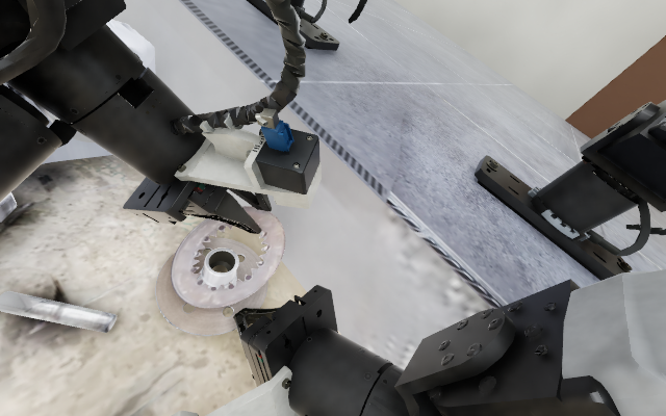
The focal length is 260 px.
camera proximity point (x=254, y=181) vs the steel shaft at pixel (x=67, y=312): Point (x=254, y=181)
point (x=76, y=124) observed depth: 14.3 cm
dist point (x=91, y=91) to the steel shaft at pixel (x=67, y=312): 17.3 cm
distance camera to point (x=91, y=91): 13.3 cm
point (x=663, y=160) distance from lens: 19.9 cm
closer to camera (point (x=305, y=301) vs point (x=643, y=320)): Point (x=643, y=320)
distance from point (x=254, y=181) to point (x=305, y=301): 9.3 cm
